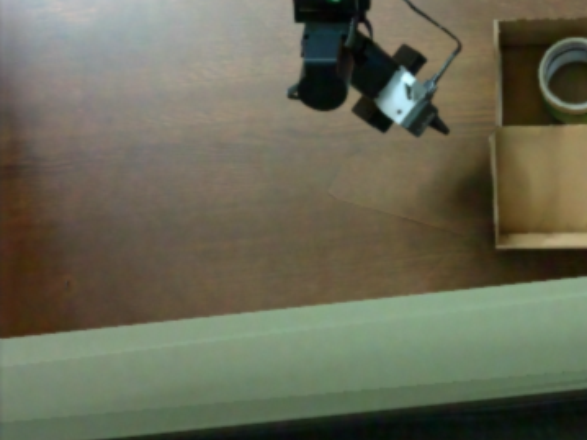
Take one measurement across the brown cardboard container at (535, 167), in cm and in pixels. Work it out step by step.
Real size ≈ 28.1 cm
Edges: (575, 18), (575, 248)
Size in the image = 248 − 18 = 230 px
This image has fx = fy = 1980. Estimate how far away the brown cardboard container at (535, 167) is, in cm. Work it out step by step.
Distance from the camera = focal length × real size / size in the image = 1980 × 28.1 / 230 = 241.9 cm
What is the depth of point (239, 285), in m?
2.439
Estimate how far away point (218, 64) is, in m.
2.507
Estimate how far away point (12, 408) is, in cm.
108.0
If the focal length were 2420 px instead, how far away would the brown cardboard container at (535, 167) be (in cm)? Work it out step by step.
Distance from the camera = focal length × real size / size in the image = 2420 × 28.1 / 230 = 295.7 cm
